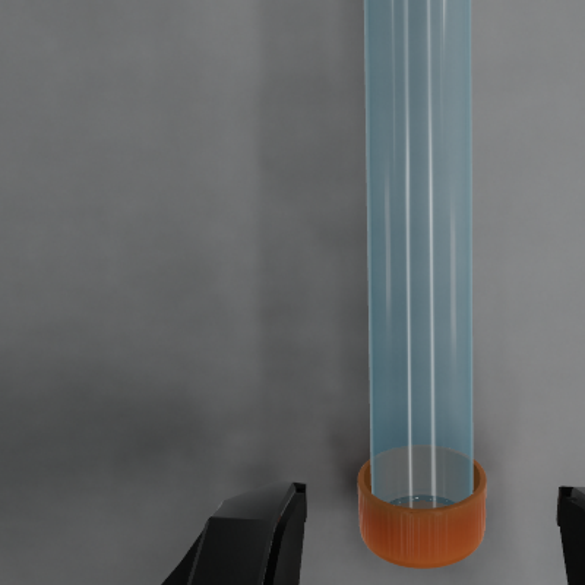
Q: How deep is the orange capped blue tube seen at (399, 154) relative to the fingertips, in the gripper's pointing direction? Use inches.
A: Along the gripper's pointing direction, the orange capped blue tube seen at (399, 154) lies ahead of the fingertips by 0.5 inches.
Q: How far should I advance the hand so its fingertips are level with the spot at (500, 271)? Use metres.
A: The spot at (500, 271) lies ahead of the gripper tips, along the gripper axis, by 0.032 metres.
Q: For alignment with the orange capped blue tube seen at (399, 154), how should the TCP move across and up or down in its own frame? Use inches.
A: To line the gripper up with the orange capped blue tube seen at (399, 154) in its own frame, it should move 0.1 inches to the left and 1.8 inches up.
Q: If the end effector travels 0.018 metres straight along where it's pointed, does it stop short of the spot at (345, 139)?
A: Yes
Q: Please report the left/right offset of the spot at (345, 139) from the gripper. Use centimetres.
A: In the left-right direction, the spot at (345, 139) is displaced from the claw by 1.1 centimetres to the left.
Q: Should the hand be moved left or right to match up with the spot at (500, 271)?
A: The spot at (500, 271) lies to the gripper's right.
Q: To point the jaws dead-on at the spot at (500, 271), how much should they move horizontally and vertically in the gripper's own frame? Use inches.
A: To line the gripper up with the spot at (500, 271) in its own frame, it should move 0.5 inches to the right and 0.9 inches up.
